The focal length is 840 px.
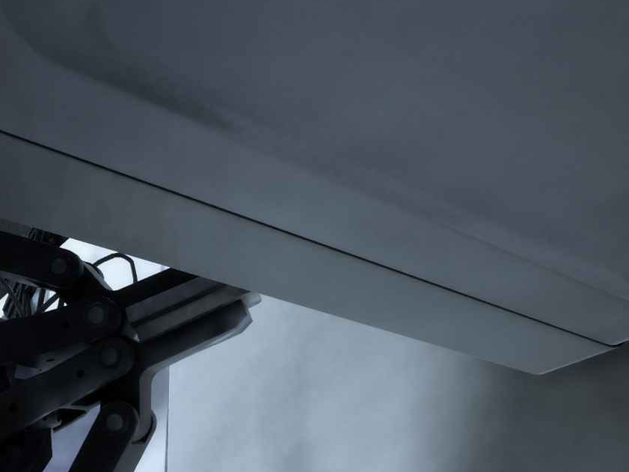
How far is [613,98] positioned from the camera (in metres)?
0.142

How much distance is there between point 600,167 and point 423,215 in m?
0.037

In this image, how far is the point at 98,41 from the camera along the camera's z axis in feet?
0.402

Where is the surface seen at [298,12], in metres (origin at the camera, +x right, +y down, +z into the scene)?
(-0.002, -0.032, 0.120)

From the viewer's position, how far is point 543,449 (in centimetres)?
29.0

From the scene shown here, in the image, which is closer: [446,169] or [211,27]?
[211,27]

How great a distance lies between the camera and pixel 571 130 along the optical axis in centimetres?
14.9

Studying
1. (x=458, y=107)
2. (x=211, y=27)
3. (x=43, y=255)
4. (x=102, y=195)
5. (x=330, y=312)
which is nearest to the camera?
(x=211, y=27)

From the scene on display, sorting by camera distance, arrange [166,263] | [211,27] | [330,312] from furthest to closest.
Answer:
[330,312], [166,263], [211,27]

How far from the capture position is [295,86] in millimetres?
134

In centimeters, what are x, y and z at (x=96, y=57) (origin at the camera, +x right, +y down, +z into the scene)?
(-3.3, -2.7, 12.6)

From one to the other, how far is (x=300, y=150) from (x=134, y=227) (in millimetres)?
45

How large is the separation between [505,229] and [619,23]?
62 mm

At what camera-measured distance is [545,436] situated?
0.954ft

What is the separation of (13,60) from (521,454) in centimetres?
23.0

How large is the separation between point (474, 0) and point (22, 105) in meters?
0.074

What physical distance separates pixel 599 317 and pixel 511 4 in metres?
0.135

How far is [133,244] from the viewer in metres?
0.182

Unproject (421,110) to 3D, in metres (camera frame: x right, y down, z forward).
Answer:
(0.018, -0.021, 0.141)

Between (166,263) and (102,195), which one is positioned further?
(166,263)

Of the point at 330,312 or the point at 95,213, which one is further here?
the point at 330,312

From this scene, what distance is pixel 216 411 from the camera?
0.452 meters

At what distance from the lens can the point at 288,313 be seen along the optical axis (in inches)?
16.78
